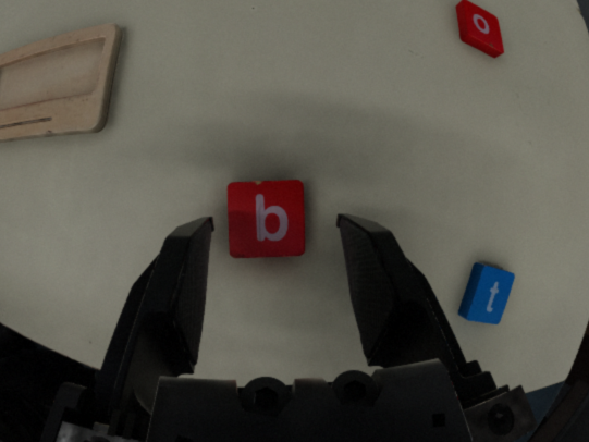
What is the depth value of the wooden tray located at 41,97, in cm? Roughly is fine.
11 centimeters.

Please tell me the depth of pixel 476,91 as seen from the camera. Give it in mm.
140 millimeters.

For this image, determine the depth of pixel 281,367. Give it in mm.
136 millimeters.

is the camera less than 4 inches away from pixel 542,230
No.

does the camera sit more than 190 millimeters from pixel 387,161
No.

